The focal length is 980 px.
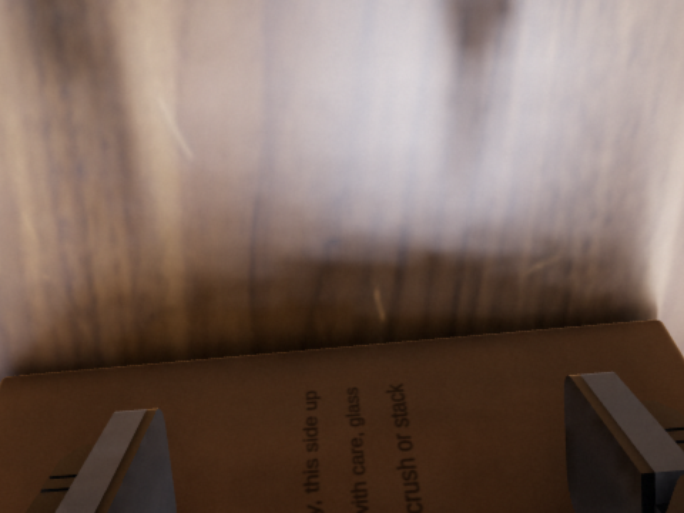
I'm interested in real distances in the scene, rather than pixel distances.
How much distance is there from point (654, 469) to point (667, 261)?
0.111 meters

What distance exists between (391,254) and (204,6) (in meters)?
0.066

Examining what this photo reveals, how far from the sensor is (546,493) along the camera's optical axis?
176 millimetres

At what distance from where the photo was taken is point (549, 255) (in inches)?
8.53

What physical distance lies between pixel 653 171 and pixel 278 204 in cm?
7.9

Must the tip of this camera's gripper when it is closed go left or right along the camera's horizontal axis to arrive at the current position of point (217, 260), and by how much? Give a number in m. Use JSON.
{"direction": "left", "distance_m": 0.031}

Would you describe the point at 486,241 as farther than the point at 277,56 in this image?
Yes

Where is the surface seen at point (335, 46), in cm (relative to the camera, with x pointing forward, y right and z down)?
(19.3, -0.1, -4.1)

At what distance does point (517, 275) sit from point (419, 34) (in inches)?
2.33

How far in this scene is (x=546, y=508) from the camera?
173 millimetres

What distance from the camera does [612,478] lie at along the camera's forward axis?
0.129 m

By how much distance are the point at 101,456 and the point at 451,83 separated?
0.345 ft

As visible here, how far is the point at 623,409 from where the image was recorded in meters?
0.134

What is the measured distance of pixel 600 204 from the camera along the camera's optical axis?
0.694 feet

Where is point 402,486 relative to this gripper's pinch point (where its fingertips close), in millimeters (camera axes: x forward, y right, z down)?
(27, 7, 11)

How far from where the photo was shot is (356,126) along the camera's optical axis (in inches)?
7.91

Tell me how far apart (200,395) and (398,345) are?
4.5cm

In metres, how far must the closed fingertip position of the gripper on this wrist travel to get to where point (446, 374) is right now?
0.060

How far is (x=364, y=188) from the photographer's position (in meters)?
0.207

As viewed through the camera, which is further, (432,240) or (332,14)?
(432,240)

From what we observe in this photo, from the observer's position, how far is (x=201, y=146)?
201 mm

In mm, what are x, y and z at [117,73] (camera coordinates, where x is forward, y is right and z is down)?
(194, -44, -36)

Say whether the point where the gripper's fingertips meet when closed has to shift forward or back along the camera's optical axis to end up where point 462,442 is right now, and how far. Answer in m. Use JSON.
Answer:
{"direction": "forward", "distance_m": 0.037}

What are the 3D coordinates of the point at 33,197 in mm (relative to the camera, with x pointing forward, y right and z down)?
(205, -65, -12)

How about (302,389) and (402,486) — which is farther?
(302,389)
